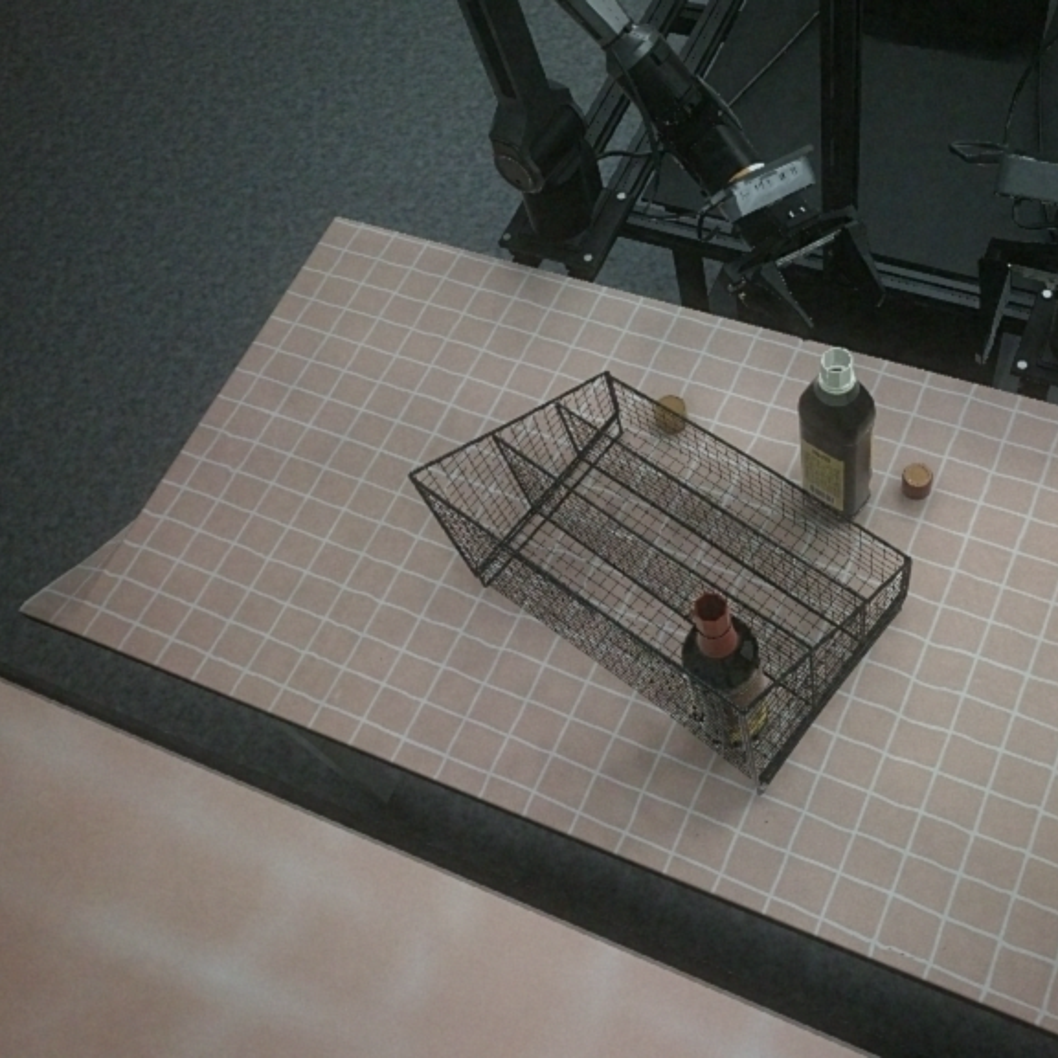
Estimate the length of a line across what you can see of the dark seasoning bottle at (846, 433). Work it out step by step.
Real size ≈ 6.7 cm
Edges: (799, 433), (874, 433)
Size in the image = 874 - 799 = 75 px
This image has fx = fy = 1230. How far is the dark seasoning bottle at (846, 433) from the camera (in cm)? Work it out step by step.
Depth = focal length * real size / size in the image = 1230 * 6.7 / 75 = 109.9 cm
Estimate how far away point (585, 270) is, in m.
1.39
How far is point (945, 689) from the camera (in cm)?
111.0
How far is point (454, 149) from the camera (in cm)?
255.1
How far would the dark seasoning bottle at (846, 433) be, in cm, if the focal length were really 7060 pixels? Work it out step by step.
Depth = focal length * real size / size in the image = 7060 * 6.7 / 75 = 630.7 cm
